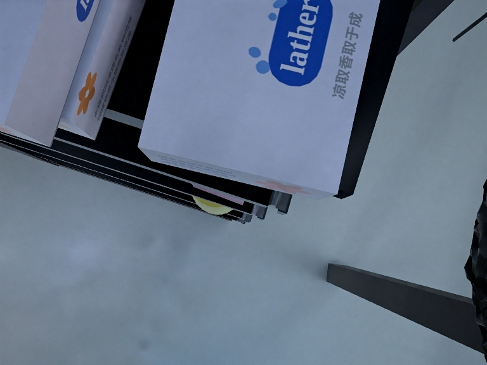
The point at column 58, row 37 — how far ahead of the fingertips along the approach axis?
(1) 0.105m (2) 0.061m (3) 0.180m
(2)
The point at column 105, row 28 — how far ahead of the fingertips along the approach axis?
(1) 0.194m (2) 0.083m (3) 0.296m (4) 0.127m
(2)
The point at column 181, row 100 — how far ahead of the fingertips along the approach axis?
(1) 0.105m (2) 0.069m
(2)
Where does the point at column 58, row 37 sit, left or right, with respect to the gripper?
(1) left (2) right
(1)
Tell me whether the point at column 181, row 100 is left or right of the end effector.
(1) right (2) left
(2)
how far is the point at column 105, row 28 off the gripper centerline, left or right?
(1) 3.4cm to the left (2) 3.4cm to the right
(1)
